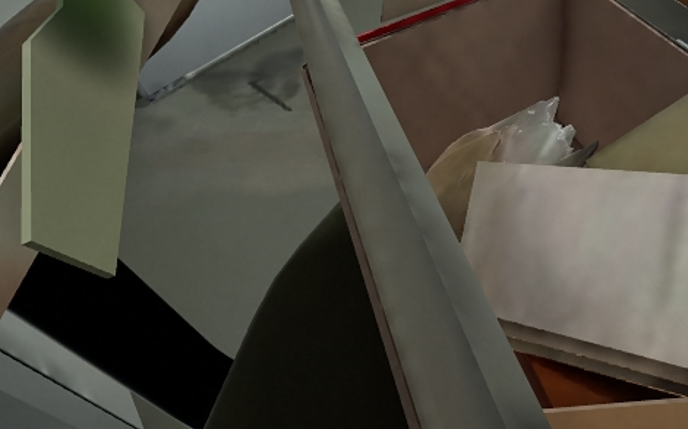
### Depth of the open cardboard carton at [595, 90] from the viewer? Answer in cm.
Close to 32.3 cm.

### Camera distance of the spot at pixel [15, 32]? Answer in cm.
About 28.1 cm.

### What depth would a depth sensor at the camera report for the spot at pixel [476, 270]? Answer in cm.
21.5 cm from the camera.

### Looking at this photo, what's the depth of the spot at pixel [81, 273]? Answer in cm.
It's about 30.9 cm away.

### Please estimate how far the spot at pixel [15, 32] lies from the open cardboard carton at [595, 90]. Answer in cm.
34.4 cm or so.

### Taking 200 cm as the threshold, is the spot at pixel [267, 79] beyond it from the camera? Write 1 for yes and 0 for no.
0

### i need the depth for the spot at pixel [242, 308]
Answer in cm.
Roughly 97.5 cm.

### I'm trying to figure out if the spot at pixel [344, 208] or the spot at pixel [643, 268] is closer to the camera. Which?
I'd say the spot at pixel [643, 268].

